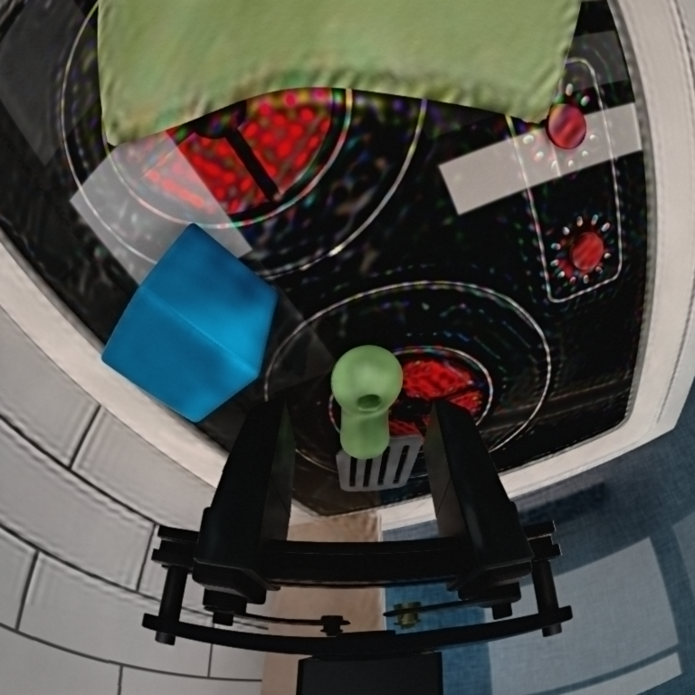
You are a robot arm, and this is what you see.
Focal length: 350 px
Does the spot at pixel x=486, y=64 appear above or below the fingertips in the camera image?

above

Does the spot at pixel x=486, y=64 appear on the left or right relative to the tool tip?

right

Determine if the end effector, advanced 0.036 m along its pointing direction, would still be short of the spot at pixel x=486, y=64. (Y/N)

N

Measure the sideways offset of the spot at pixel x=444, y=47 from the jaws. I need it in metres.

0.016 to the right

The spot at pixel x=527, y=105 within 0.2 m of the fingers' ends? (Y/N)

Y

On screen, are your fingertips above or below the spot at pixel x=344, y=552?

above

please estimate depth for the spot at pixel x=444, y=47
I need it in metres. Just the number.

0.051

